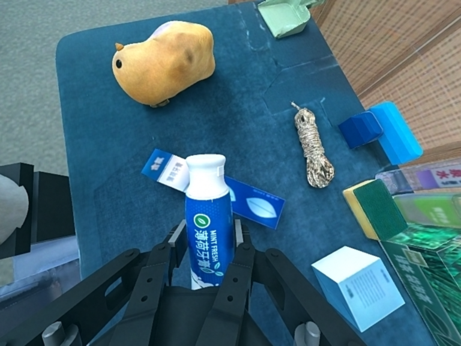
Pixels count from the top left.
How much space is there between your fingertips and the clear bottle at pixel [430, 208]? Use cm. Just the number.

38.1

Would the box at pixel [359, 299] remain out ahead of the end effector after it moves 2 centimetres forward?

Yep

Which is closer to the manipulator's fingertips, the blue toy block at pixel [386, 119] or the yellow plush toy at pixel [147, 74]?

yellow plush toy

camera view, up or down, to get the fingers pointed at the box at pixel [359, 299]

down

Is the box at pixel [359, 299] located at the right of the gripper, in this picture?

Yep

